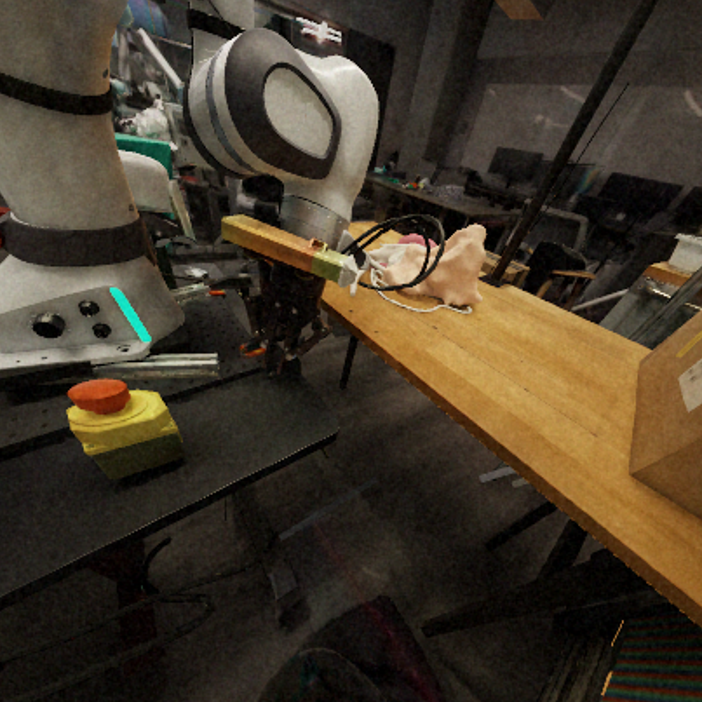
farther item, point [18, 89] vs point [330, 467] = point [330, 467]
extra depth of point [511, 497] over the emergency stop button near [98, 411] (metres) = 0.98
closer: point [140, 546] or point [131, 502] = point [131, 502]
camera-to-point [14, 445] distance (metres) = 0.27
